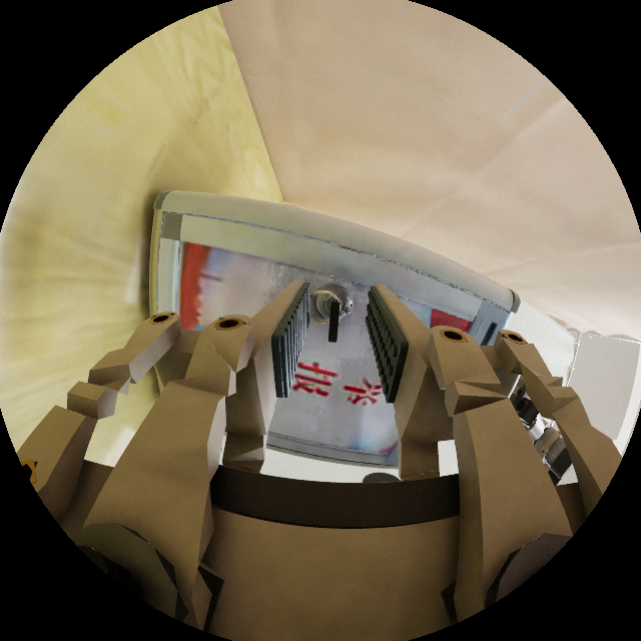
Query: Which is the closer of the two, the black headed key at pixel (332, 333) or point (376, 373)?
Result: The black headed key at pixel (332, 333), by the look of it.
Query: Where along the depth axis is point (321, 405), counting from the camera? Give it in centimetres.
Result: The camera is 17 cm from point (321, 405).
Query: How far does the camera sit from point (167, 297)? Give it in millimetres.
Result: That's 138 mm.
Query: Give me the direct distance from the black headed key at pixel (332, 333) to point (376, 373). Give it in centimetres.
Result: About 6 cm.
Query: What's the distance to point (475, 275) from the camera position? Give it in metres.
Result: 0.12 m from the camera.
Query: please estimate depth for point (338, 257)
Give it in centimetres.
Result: Around 12 cm.
